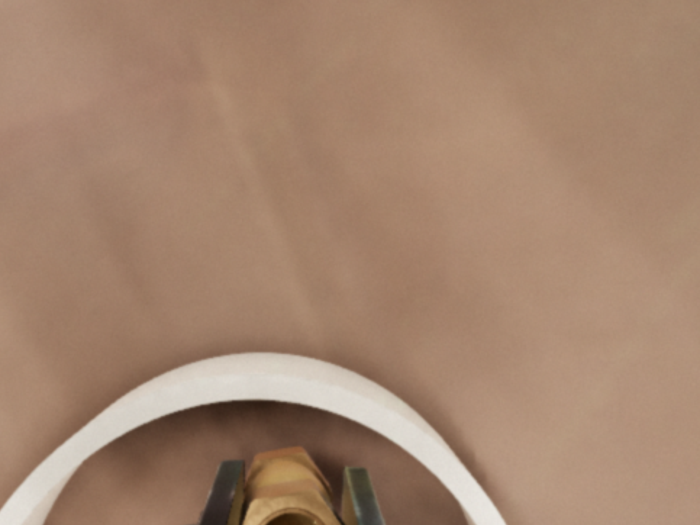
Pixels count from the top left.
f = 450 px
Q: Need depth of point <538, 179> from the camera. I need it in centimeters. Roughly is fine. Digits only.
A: 16
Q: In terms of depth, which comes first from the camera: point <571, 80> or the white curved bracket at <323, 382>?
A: white curved bracket at <323, 382>
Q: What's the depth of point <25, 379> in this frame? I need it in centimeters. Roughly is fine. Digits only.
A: 14
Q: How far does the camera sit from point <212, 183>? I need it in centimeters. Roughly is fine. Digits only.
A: 15
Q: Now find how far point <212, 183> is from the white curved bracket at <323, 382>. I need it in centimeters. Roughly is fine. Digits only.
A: 7
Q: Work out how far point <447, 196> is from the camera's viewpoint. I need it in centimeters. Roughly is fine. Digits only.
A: 16
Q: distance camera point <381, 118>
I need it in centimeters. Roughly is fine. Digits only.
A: 16
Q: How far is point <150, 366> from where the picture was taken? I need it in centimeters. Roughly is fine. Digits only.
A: 15
